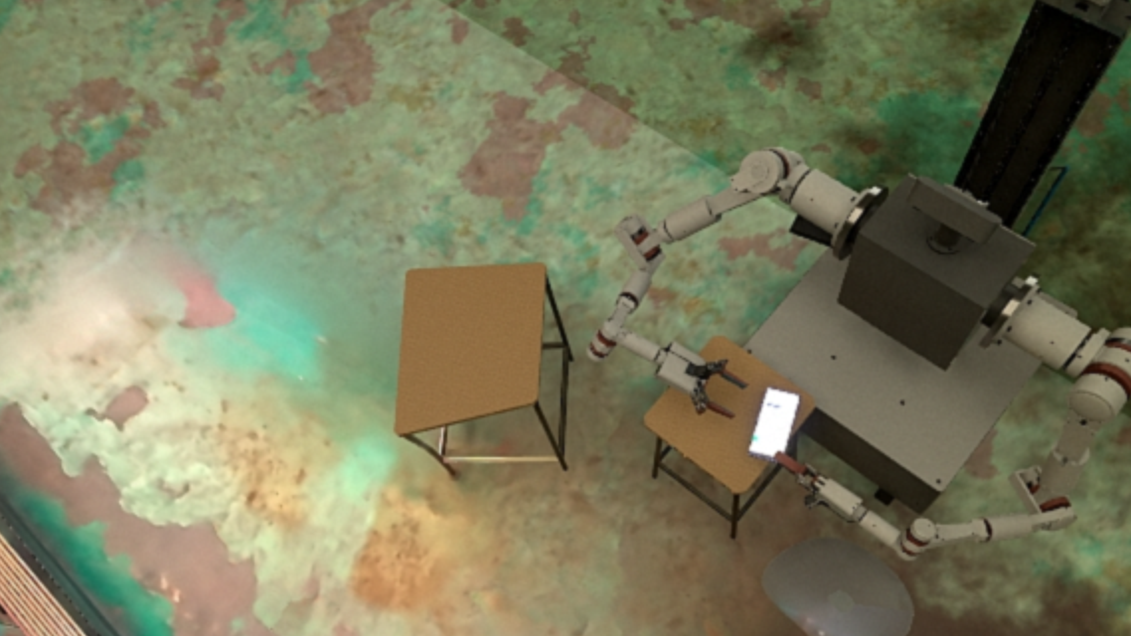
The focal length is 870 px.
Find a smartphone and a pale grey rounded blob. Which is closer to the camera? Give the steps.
Smartphone: pixel (776, 428), depth ≈ 190.7 cm
Pale grey rounded blob: pixel (847, 579), depth ≈ 211.8 cm
Depths: 190.7 < 211.8
Closer to the camera: smartphone
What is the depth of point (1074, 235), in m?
2.51
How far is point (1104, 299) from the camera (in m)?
2.43
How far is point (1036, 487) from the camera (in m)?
1.85
